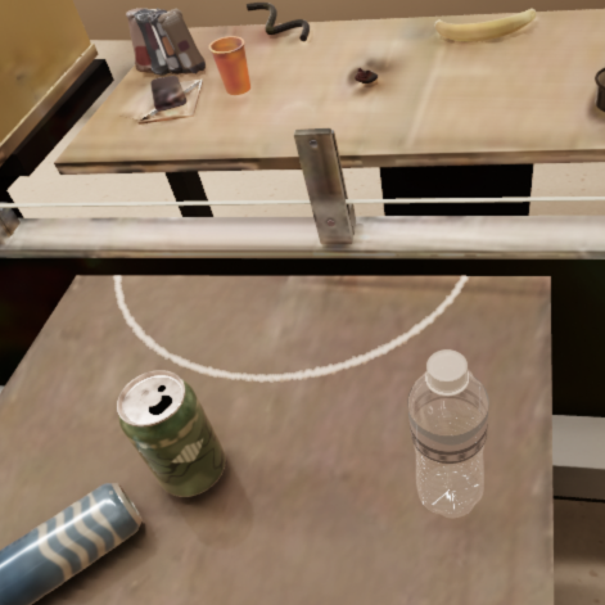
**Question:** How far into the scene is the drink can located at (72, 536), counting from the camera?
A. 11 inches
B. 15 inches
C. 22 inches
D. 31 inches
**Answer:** C. 22 inches

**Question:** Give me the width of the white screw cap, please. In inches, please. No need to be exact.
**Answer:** 1 inch

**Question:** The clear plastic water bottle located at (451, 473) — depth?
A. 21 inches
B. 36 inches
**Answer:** A. 21 inches

